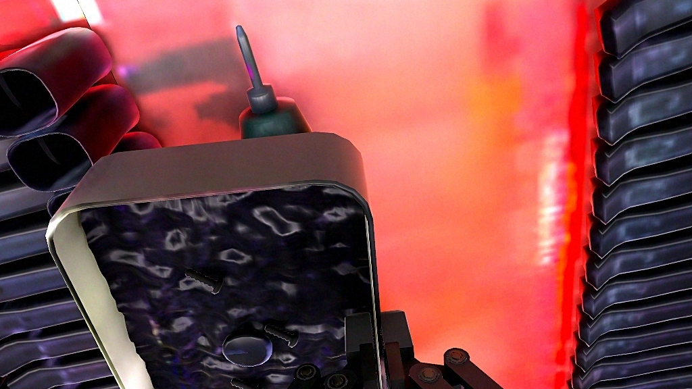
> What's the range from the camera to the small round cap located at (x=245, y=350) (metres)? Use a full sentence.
In camera coordinates, the small round cap located at (x=245, y=350) has a depth of 0.180 metres.
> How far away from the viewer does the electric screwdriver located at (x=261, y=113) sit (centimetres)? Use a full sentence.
The electric screwdriver located at (x=261, y=113) is at a depth of 21.8 centimetres.
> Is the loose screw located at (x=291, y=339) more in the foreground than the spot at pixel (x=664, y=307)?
yes
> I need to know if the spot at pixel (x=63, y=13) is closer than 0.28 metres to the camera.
yes
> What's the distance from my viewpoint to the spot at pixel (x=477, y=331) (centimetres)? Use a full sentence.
The range from the camera to the spot at pixel (x=477, y=331) is 34.5 centimetres.
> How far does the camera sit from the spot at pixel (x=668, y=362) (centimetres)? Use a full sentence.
The distance from the camera to the spot at pixel (x=668, y=362) is 34.3 centimetres.
